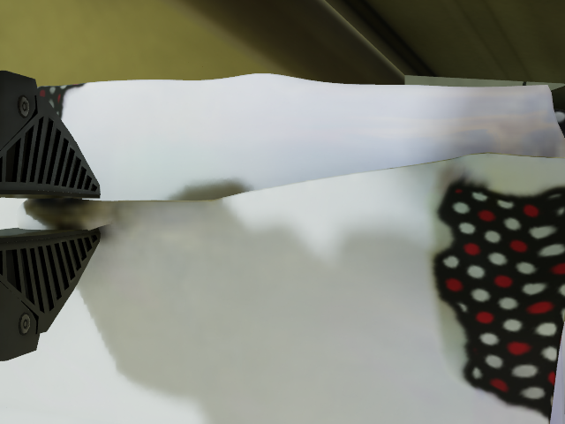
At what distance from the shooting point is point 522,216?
0.168m

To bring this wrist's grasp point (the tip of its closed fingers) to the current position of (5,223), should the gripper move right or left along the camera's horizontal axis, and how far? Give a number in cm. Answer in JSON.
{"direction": "left", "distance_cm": 2.8}

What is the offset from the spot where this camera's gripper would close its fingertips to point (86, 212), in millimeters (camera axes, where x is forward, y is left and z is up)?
(-12, -13, 0)

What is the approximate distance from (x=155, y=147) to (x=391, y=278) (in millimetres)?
117

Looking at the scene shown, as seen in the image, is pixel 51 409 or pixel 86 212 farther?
pixel 51 409

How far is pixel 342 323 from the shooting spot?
0.185m

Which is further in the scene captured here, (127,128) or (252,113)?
(127,128)

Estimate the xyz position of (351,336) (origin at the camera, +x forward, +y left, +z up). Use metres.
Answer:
(0.184, -0.020, -0.036)

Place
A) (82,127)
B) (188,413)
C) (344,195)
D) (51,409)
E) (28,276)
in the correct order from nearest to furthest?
(28,276), (344,195), (188,413), (51,409), (82,127)

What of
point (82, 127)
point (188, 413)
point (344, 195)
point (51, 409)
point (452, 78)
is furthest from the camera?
point (452, 78)

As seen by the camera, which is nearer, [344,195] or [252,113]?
[344,195]

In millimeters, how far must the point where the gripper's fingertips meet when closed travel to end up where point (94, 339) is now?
46

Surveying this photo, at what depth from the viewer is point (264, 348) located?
0.194 meters

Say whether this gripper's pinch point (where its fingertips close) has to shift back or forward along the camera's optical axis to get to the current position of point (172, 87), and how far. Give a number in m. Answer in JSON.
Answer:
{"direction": "forward", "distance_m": 0.052}

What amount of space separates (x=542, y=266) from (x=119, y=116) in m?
0.176

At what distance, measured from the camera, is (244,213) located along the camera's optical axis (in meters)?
0.195

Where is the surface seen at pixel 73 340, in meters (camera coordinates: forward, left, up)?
(0.222, 0.072, -0.045)

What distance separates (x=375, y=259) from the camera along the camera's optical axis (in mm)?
181

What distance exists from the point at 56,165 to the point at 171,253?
4.6cm

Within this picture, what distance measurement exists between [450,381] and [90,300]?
12.0 centimetres

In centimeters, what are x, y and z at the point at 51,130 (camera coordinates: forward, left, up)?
(17.1, 6.2, 2.2)

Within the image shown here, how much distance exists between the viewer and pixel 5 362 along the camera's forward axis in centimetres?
23.5

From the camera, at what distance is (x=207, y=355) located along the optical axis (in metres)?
0.202

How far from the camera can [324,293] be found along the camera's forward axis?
0.612 feet

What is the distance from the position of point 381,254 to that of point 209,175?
0.084m

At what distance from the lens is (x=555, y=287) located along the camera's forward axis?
0.540 ft

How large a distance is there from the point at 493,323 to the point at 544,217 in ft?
0.101
